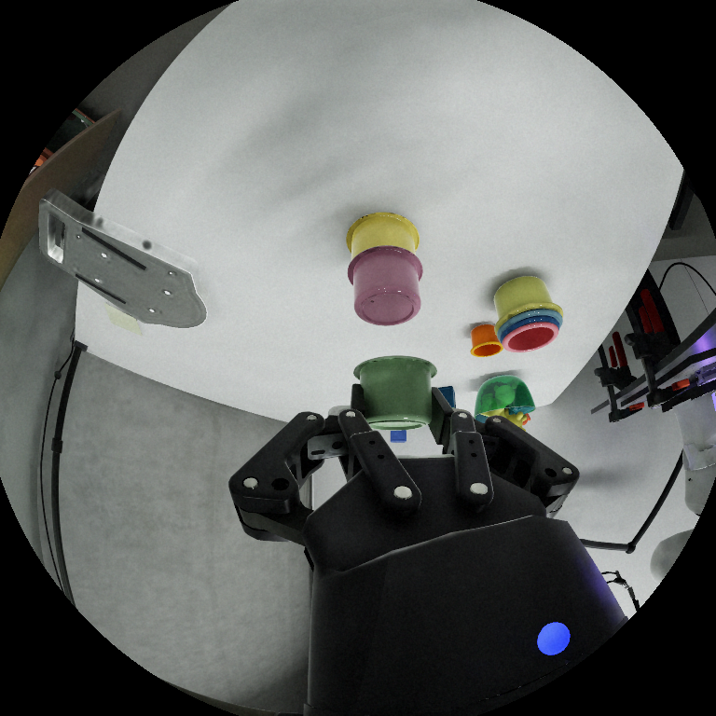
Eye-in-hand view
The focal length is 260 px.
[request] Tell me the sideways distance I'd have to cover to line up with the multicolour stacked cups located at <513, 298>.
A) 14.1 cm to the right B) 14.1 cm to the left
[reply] A
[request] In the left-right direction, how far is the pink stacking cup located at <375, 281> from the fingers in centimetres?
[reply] 1.2 cm to the left
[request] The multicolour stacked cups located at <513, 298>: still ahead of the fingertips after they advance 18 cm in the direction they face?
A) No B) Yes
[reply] A
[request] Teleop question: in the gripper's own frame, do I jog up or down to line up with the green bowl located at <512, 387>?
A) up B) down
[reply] B
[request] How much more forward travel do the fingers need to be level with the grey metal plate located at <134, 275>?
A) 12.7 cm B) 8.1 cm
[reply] B
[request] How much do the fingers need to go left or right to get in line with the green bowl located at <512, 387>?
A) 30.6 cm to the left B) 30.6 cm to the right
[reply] B
